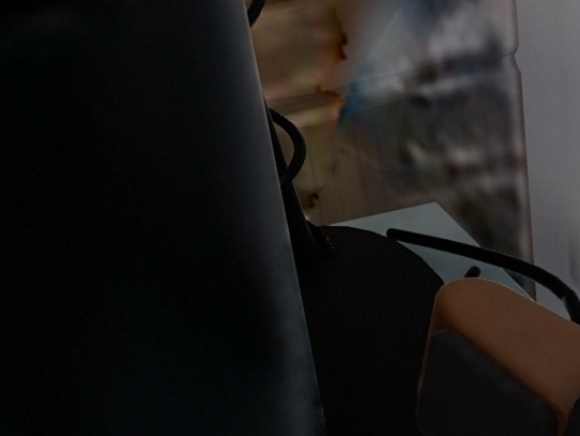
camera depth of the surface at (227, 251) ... 3.4 inches.
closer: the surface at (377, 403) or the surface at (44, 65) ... The surface at (44, 65).
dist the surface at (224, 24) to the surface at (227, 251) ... 1.2 inches.
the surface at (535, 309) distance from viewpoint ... 4.2 inches.
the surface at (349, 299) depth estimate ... 10.0 inches.
